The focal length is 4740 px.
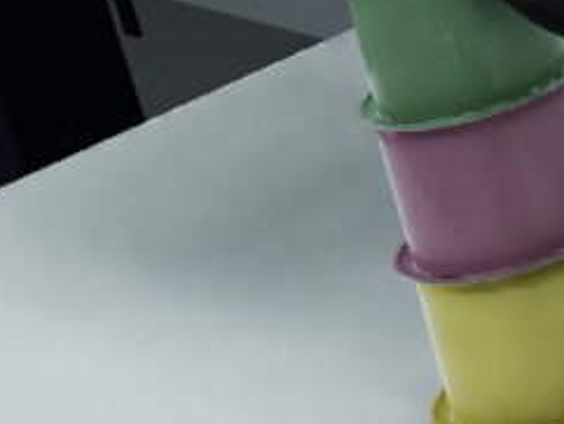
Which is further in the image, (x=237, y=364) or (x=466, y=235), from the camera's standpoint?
(x=237, y=364)

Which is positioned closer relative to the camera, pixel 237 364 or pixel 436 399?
pixel 436 399

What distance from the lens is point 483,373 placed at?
1.102 metres

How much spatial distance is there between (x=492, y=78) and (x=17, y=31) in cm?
121.1

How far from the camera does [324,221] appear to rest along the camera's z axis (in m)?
1.295

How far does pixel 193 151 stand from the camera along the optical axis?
54.68 inches

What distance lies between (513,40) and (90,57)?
4.025 ft

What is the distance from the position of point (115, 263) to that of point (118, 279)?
1.4cm

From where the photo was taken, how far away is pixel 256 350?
1.215 metres

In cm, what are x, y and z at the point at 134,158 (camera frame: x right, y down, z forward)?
(-4.4, -1.6, 139.9)

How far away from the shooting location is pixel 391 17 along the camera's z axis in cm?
107.9

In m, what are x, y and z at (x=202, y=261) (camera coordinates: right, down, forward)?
(-0.022, 0.013, 1.293)

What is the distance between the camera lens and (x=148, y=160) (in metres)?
1.393

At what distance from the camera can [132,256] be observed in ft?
4.313

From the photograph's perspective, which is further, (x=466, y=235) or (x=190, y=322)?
(x=190, y=322)

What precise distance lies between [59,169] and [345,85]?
89 millimetres

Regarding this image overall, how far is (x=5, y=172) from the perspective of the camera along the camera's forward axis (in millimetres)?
2313

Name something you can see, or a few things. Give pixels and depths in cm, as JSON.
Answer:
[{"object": "pink stacking cup", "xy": [483, 230], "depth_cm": 108.9}]
